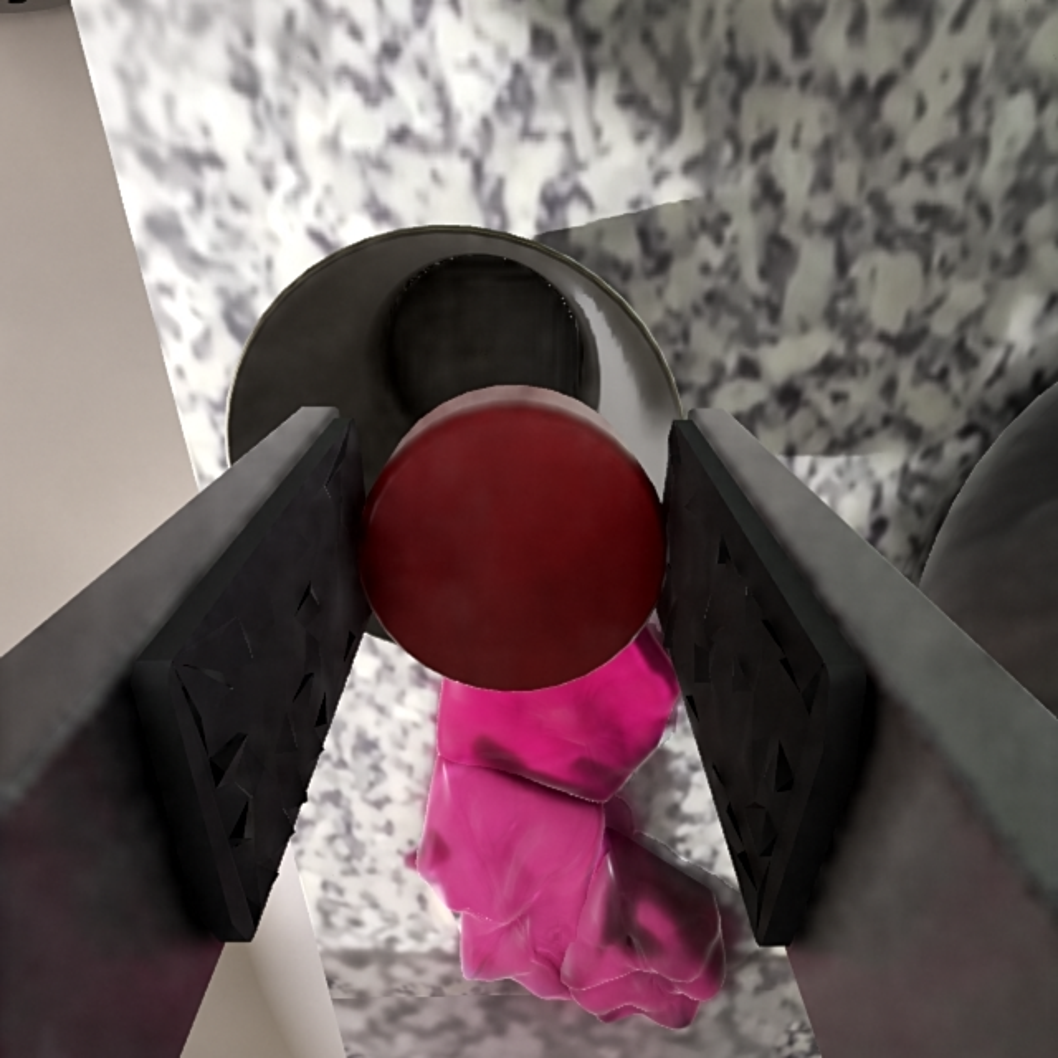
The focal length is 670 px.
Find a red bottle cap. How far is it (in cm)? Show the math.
Position in the image: (488, 582)
Endpoints: (405, 435), (621, 652)
Span in the image = √((621 - 405)² + (652 - 435)²) = 306 px
True span ≈ 3.3 cm
Distance = focal length · true span / span in the image = 670 · 3.3 / 306 = 7.2 cm
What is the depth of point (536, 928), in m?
0.307
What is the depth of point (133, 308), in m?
1.060
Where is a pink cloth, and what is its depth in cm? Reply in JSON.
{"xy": [590, 896], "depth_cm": 30.6}
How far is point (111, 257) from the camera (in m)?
1.025
